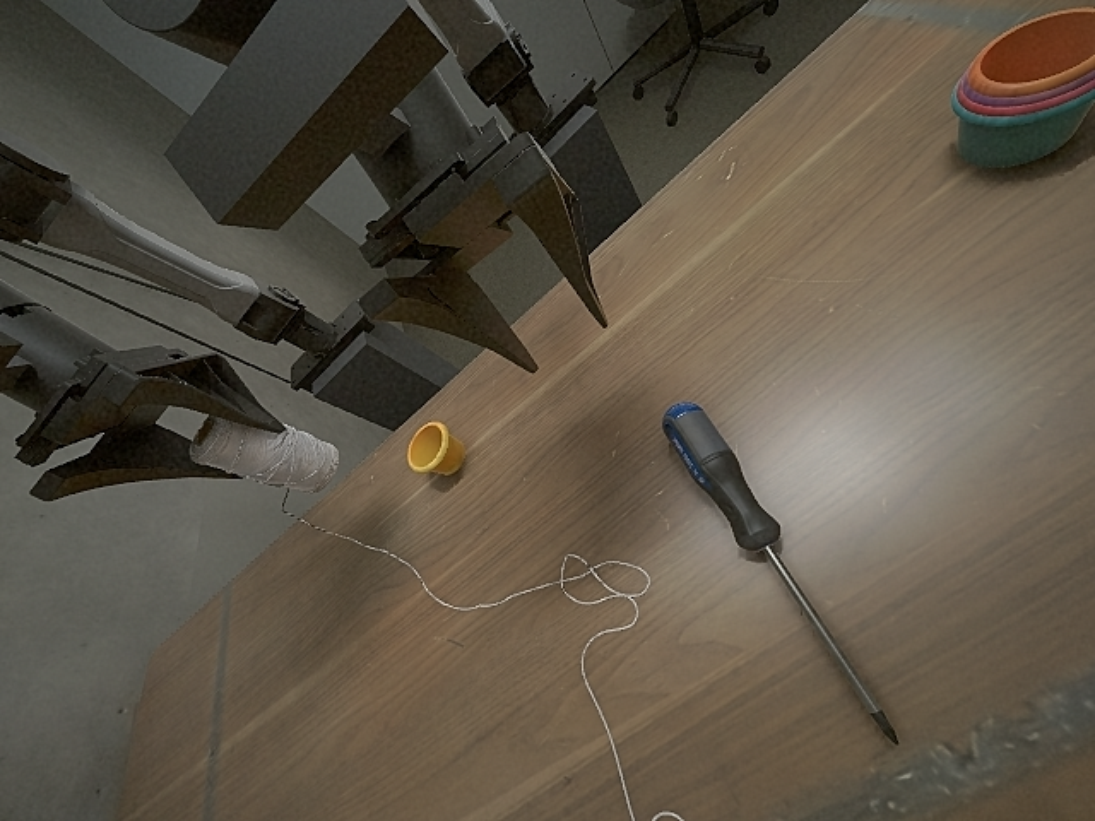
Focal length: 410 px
the pink stacking cup at [1078, 93] camera depth - 23.4 cm
the yellow stacking cup at [450, 452]_width - 6.1 cm
